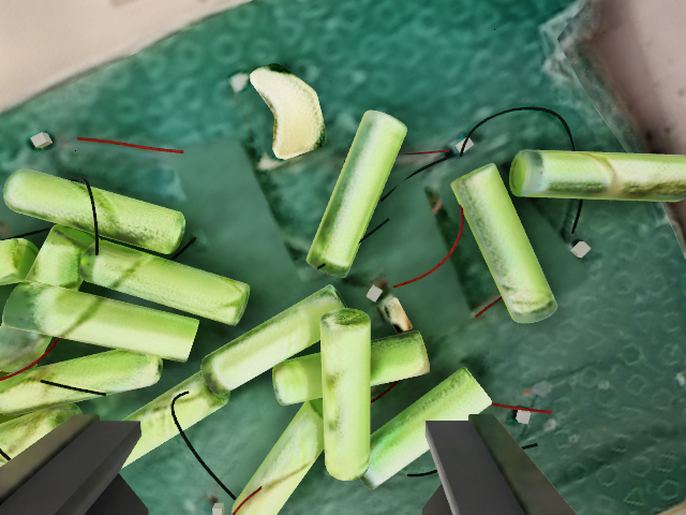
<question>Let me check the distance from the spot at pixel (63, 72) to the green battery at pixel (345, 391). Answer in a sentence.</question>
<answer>Measured point to point, the spot at pixel (63, 72) and the green battery at pixel (345, 391) are 14.2 cm apart.</answer>
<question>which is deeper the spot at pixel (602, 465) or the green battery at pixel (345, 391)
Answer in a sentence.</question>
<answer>Comparing how far the spot at pixel (602, 465) and the green battery at pixel (345, 391) are from the camera, the farther is the spot at pixel (602, 465).</answer>
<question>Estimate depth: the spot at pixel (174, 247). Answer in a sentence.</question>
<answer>The spot at pixel (174, 247) appears at a camera distance of 12.6 cm.</answer>
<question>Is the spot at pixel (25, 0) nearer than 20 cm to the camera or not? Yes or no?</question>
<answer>Yes</answer>
